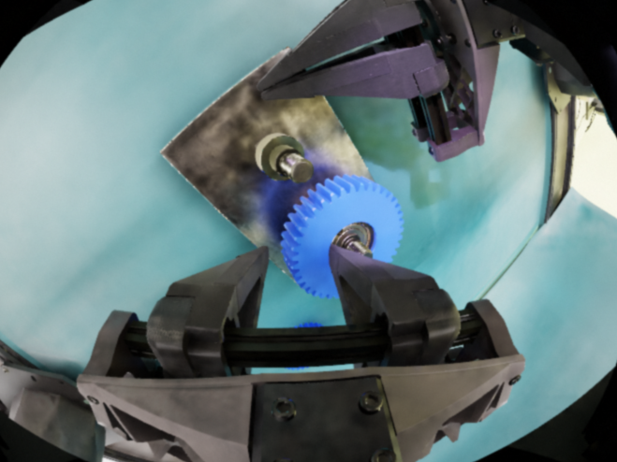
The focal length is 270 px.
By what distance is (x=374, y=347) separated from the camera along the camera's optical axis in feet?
0.264

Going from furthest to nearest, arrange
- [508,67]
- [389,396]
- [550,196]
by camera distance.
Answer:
1. [550,196]
2. [508,67]
3. [389,396]

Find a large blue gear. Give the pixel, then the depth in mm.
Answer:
(315, 227), 152 mm

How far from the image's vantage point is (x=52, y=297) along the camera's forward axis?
159 millimetres

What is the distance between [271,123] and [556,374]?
2.001 ft

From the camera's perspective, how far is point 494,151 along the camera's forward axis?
0.974 feet

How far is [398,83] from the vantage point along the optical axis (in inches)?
4.35

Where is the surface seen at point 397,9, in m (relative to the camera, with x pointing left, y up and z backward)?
(-0.041, 0.095, -0.086)

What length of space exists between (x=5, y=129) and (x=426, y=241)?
1.388 ft

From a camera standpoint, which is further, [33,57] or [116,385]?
[33,57]

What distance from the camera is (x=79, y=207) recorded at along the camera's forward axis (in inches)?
5.70

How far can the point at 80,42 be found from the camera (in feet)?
0.320

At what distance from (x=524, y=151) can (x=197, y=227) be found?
0.481m

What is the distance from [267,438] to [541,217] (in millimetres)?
715

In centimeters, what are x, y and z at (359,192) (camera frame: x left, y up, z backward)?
(-2.9, 2.2, -15.2)

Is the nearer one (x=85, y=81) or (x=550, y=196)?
(x=85, y=81)

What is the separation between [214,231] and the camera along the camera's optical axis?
19.8cm

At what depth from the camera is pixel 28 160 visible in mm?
112
